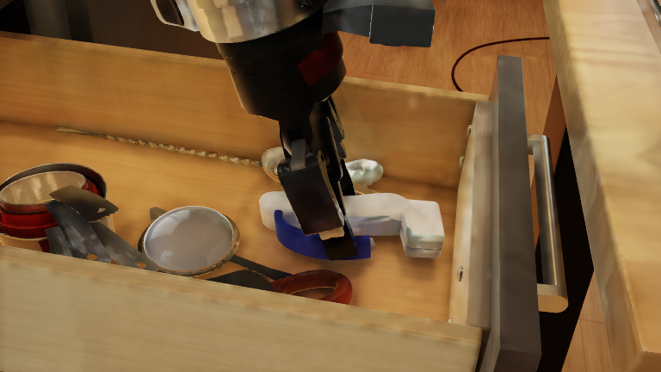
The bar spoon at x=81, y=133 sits 647 millimetres from the camera.
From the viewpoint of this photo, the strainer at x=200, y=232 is 506 millimetres away.
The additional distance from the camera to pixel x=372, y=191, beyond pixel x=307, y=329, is 214 millimetres.
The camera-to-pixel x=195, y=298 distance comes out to 376 millimetres.
